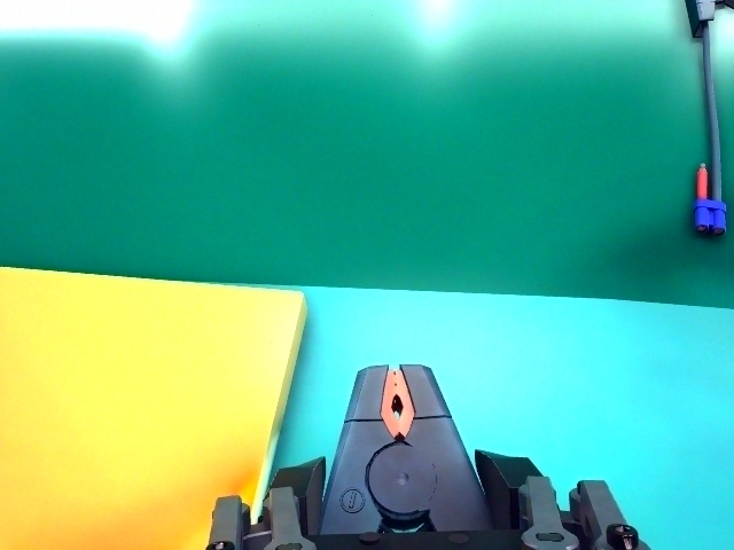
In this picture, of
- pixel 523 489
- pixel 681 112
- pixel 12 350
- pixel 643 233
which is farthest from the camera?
pixel 681 112

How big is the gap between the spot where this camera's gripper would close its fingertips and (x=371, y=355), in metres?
0.14

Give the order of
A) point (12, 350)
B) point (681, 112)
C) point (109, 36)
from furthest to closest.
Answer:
point (109, 36) → point (681, 112) → point (12, 350)

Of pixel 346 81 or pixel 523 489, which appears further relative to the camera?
pixel 346 81

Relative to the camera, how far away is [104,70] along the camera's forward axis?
559 mm

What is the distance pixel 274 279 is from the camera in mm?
401

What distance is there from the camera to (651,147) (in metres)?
0.46

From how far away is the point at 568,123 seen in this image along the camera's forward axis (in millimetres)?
483

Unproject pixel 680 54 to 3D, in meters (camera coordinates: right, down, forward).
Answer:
(0.283, -0.199, 0.532)

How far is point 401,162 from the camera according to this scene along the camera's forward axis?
0.46 meters

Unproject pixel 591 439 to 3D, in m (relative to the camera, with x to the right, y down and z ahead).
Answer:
(0.123, 0.090, 0.324)

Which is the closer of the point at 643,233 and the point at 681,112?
the point at 643,233

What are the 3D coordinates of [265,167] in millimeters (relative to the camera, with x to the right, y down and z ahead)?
(-81, -85, 468)

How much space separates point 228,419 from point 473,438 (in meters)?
0.13

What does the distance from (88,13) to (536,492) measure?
0.67m

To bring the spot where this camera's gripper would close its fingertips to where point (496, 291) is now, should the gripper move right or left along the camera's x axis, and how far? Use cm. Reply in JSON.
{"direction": "right", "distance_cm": 7.2}

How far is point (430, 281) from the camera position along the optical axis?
394mm

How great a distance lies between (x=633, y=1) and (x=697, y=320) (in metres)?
0.38

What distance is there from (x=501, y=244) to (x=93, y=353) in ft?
0.89

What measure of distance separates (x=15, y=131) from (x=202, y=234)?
0.22m

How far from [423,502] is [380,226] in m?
0.25

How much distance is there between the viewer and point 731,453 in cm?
31.6

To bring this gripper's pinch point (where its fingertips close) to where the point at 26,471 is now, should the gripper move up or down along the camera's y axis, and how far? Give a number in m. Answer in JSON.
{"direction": "down", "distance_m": 0.030}

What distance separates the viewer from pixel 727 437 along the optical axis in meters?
0.32

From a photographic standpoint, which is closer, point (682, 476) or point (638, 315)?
point (682, 476)

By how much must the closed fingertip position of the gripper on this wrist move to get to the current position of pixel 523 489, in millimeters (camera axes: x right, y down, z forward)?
(30, -13, -67)

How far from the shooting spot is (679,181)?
0.44 m
